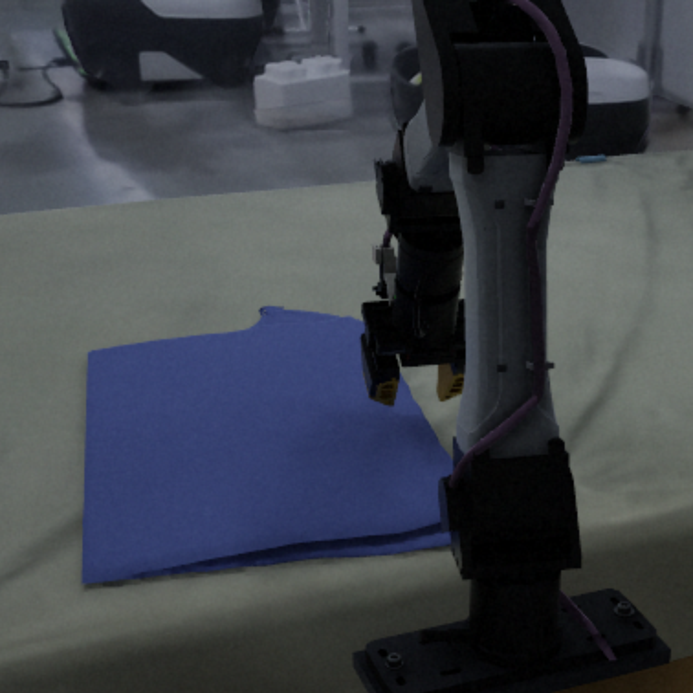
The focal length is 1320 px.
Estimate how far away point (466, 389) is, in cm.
87.8
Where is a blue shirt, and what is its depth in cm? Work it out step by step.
Pixel: (255, 479)
Opposite edges: (84, 453), (427, 421)
Apparent span = √((427 - 84)² + (453 - 421)²) = 344 px
Physical span ≈ 31.2 cm
Depth = focal length × physical span / apparent span = 1320 × 31.2 / 344 = 119.7 cm
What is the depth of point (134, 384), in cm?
133.2
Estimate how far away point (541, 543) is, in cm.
90.5
